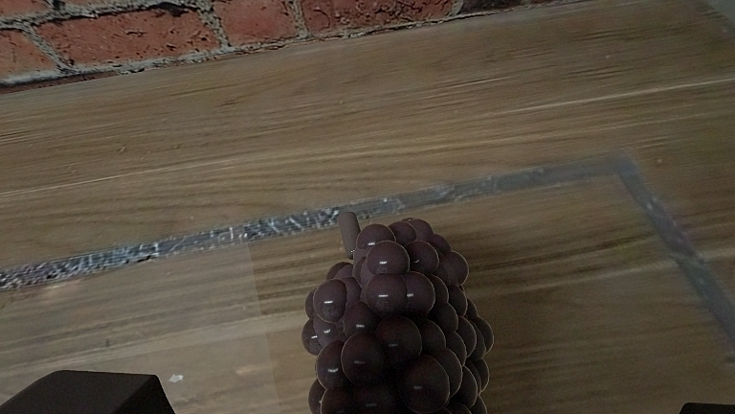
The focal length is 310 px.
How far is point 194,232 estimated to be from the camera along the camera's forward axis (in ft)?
0.905

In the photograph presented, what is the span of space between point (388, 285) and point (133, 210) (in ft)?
0.942

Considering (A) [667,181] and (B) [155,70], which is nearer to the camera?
(A) [667,181]

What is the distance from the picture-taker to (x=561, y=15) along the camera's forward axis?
39.1 cm

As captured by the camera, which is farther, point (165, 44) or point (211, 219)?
point (165, 44)

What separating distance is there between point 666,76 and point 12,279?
65.9cm

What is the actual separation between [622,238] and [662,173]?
0.268 feet

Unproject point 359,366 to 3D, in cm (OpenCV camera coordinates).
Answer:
(-0.3, 5.8, 11.2)

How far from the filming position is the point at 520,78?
34.1cm

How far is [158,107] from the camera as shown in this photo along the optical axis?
362mm

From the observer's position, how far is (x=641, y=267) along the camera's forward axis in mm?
232

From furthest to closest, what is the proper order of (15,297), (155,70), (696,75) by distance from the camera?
(155,70)
(696,75)
(15,297)

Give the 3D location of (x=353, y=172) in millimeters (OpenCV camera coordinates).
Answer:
(-13, -33, 295)

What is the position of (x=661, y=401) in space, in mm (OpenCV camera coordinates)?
(184, 121, 192)

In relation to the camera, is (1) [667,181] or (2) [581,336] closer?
(2) [581,336]

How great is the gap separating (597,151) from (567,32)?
0.186 m

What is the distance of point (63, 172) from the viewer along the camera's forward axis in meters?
0.323

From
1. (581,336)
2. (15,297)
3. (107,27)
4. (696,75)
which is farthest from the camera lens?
(107,27)

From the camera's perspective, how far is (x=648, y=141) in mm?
288

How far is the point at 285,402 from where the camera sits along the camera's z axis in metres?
0.207

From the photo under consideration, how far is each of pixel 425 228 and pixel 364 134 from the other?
178mm

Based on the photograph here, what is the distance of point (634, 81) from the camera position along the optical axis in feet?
1.069

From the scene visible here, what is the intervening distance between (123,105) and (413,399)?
1.460 ft
